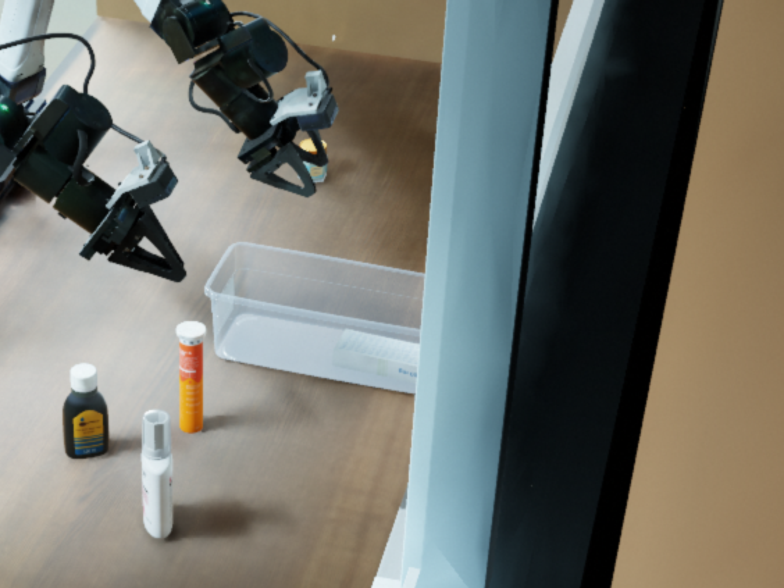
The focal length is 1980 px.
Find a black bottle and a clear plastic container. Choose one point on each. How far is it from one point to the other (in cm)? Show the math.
Black bottle: at (91, 441), depth ≈ 226.5 cm
Clear plastic container: at (298, 325), depth ≈ 238.6 cm
Offset in the image plane ≈ 27.3 cm
Depth offset = 238.6 - 226.5 = 12.1 cm
Total distance = sqrt(offset in the image plane^2 + depth offset^2) = sqrt(27.3^2 + 12.1^2) = 29.9 cm
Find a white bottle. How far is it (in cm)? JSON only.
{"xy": [160, 501], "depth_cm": 213.1}
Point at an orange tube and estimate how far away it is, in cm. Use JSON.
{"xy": [193, 382], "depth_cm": 228.6}
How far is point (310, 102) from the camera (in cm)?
242.6
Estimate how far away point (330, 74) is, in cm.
311.1
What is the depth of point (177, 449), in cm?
230.1
